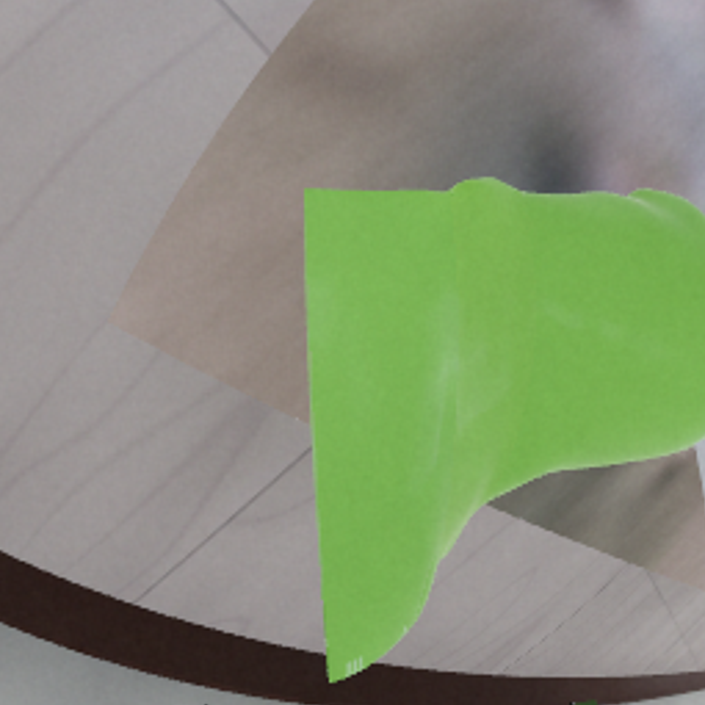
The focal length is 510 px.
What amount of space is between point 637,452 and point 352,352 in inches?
11.05

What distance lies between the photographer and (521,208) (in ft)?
1.016

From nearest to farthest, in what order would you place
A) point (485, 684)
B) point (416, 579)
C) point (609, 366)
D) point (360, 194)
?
point (360, 194), point (416, 579), point (609, 366), point (485, 684)

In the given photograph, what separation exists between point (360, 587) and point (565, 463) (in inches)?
7.67

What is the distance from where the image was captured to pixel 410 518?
0.887 ft

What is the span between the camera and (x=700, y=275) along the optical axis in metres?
0.339

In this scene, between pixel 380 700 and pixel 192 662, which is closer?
pixel 192 662

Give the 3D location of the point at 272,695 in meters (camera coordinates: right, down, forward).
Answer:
(-0.091, 0.382, 0.477)

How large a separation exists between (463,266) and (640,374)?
159mm

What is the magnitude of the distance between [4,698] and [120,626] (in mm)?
160

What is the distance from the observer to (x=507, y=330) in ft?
0.977

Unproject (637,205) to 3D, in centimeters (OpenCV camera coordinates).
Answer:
(23.6, -12.2, 36.7)

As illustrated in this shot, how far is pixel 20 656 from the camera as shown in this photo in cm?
33.9

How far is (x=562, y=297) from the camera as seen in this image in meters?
0.308

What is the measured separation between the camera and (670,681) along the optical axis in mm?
1044

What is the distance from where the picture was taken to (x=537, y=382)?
31.7 cm

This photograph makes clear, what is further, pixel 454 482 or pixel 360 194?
pixel 454 482

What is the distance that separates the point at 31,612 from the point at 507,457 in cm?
45.6

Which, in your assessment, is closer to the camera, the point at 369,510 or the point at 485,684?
the point at 369,510

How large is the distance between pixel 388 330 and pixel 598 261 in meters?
0.173

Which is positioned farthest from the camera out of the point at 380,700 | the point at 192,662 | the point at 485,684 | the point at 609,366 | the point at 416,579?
the point at 485,684

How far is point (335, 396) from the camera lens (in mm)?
238

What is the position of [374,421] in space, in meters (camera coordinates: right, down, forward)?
(0.011, 0.034, 0.249)
